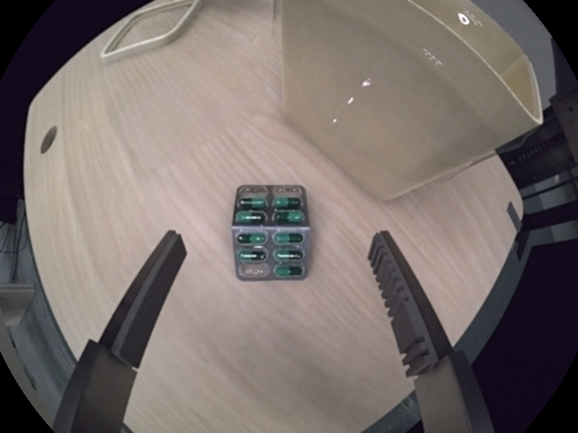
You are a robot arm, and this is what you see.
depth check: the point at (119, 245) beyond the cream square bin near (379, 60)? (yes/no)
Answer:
Yes
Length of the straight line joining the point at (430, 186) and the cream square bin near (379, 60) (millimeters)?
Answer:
163
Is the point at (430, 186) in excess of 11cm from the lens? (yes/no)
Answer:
Yes
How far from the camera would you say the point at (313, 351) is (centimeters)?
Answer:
15.4
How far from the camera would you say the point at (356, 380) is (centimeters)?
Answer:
15.0
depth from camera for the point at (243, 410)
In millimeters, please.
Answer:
139
